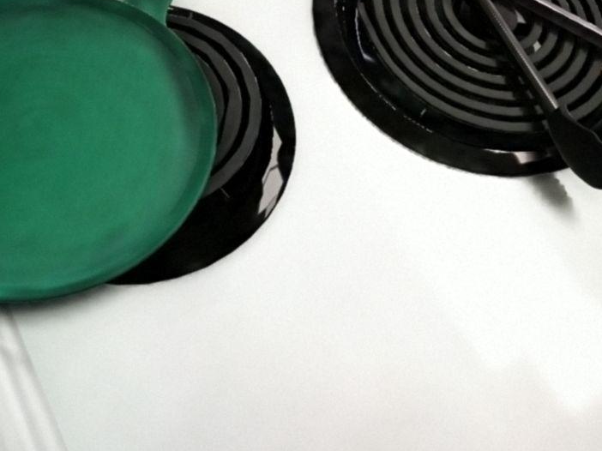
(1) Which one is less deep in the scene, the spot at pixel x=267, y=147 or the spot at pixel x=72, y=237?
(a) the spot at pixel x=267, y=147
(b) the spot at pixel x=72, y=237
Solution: b
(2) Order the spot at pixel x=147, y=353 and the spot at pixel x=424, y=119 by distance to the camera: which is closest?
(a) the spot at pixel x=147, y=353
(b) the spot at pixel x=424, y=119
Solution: a
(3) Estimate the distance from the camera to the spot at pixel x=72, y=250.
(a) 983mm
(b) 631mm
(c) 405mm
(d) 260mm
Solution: d
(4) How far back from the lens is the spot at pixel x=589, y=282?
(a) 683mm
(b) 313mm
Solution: b
